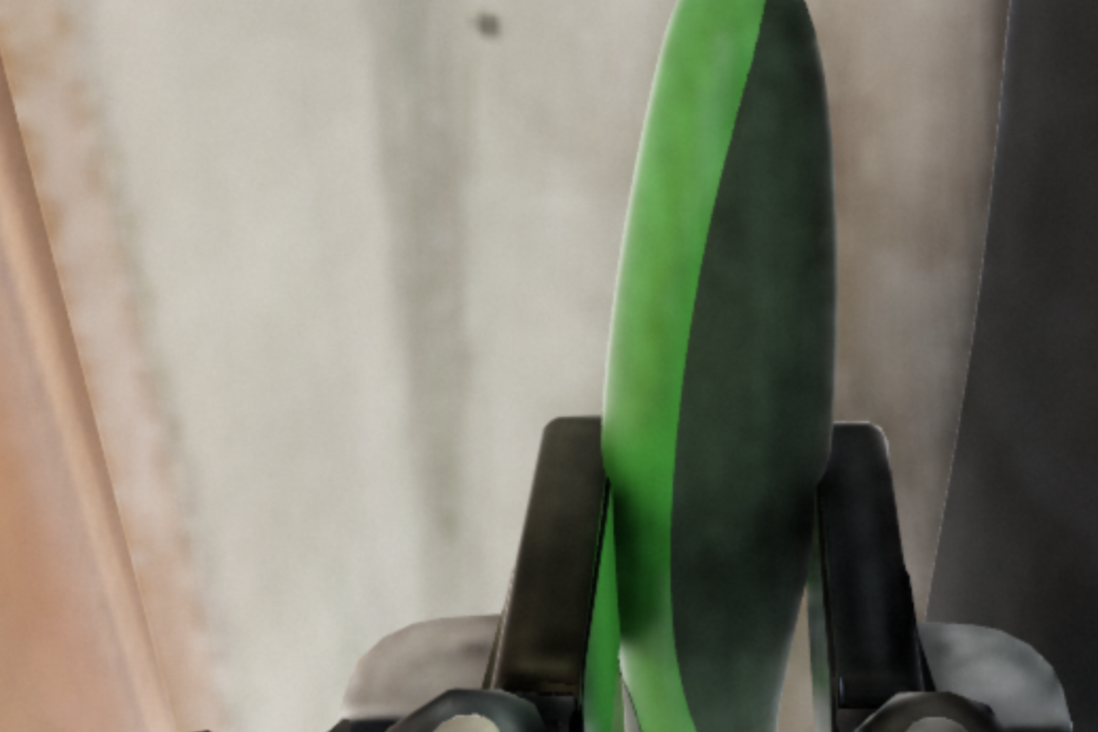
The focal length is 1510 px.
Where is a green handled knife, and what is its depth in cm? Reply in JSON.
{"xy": [741, 536], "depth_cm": 13.4}
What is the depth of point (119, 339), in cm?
12.0
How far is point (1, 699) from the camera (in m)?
0.127
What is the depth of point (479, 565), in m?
0.199
